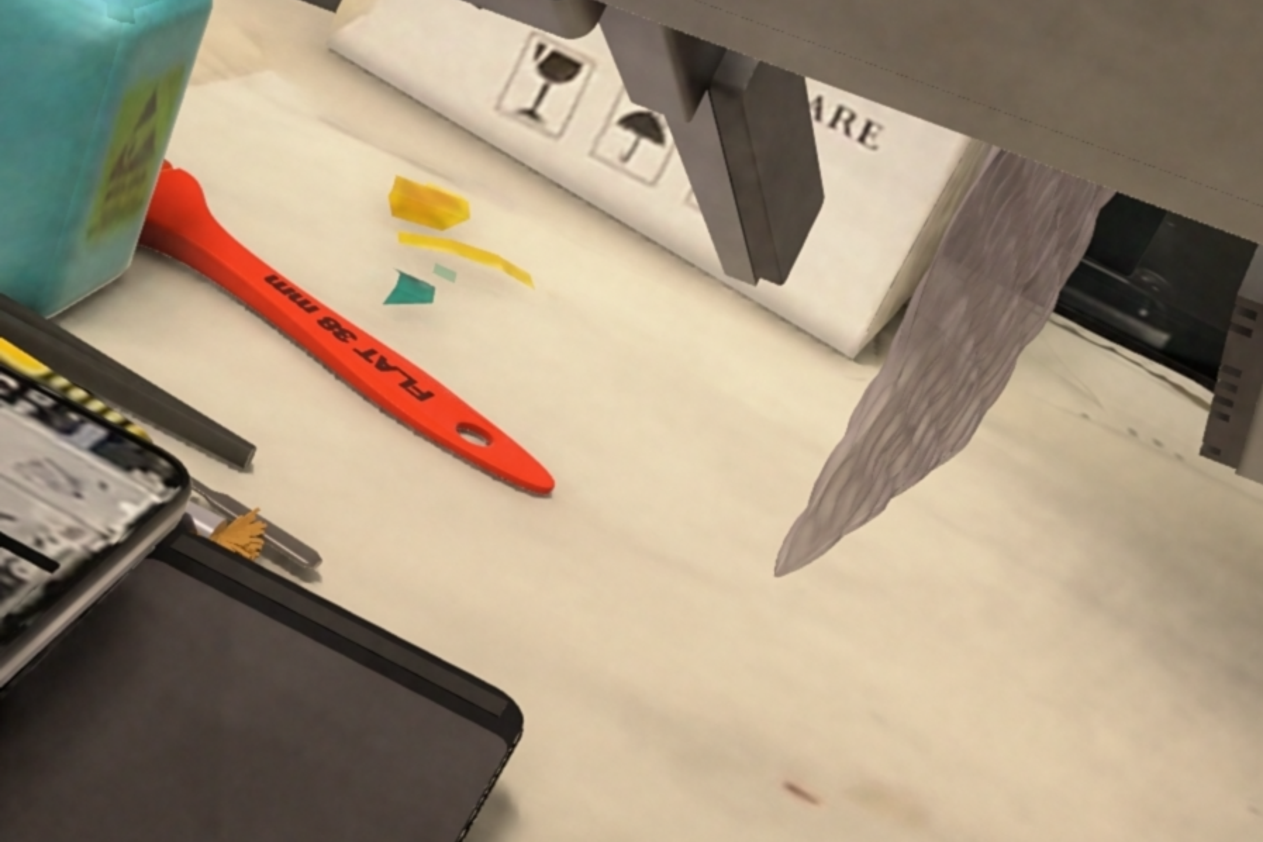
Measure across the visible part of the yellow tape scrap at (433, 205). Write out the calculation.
True size ≈ 2.2 cm
Edge pixels: (388, 192), (470, 216)
Size in pixels = √((470 - 388)² + (216 - 192)²) = 85 px
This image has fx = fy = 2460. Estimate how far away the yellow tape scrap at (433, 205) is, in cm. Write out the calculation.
Distance = focal length · true size / size in pixels = 2460 · 2.2 / 85 = 63.7 cm
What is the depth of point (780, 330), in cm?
69.4
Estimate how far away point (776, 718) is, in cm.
50.9
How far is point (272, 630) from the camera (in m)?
0.413
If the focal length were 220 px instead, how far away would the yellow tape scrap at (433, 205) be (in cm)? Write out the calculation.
Distance = focal length · true size / size in pixels = 220 · 2.2 / 85 = 5.7 cm
